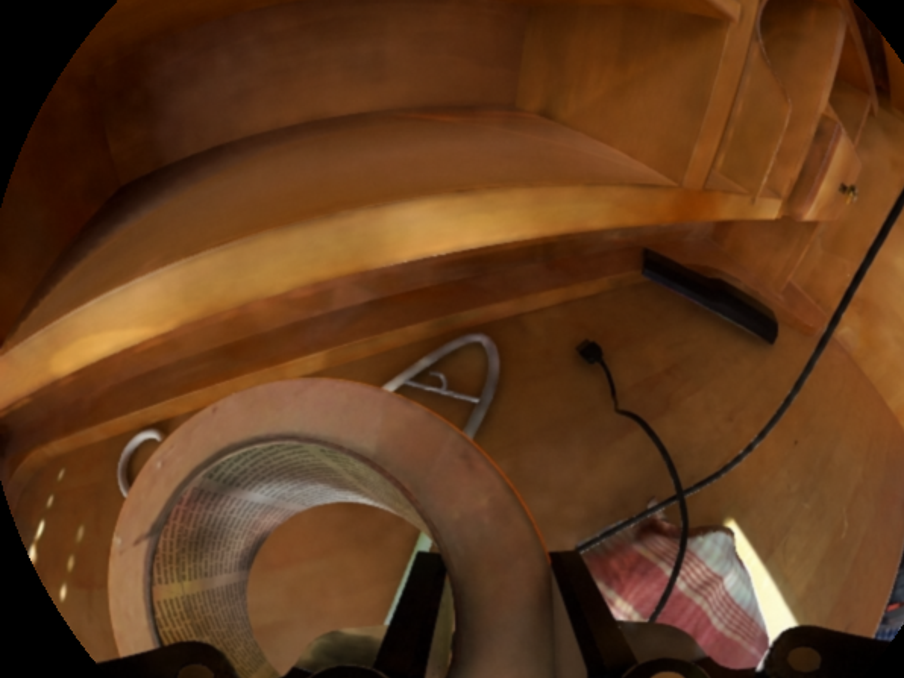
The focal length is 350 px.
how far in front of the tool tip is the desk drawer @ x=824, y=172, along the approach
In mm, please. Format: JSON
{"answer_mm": 58}

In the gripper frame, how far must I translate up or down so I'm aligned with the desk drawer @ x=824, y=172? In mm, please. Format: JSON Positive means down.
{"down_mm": -177}

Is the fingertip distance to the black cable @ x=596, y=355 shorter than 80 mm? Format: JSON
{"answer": false}

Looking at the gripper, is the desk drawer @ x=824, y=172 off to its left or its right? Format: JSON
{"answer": "right"}

